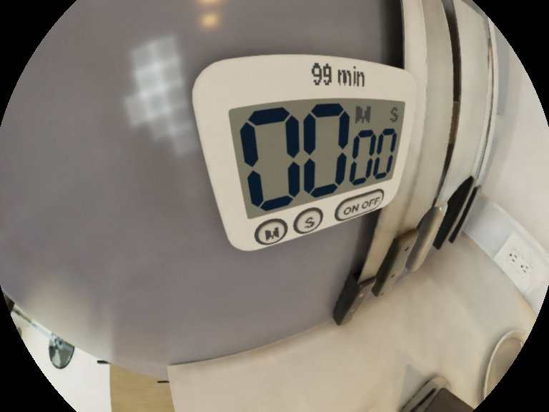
Input: Along the viewing direction, how far away is the kitchen timer near (289, 136)?
[1] 2.4 cm [2] 1.7 cm [3] 5.0 cm [4] 3.5 cm
Output: [3]
Input: what depth is point (437, 140) at
[1] 4.0 cm [2] 6.0 cm [3] 13.4 cm [4] 8.9 cm
Output: [4]
Input: Give the depth of point (391, 202) relative to the camera.
[1] 15.2 cm [2] 10.0 cm [3] 6.6 cm [4] 23.1 cm
Output: [2]
Input: How far into the scene is point (116, 249), counting from the camera?
[1] 5.2 cm [2] 7.7 cm
Output: [2]
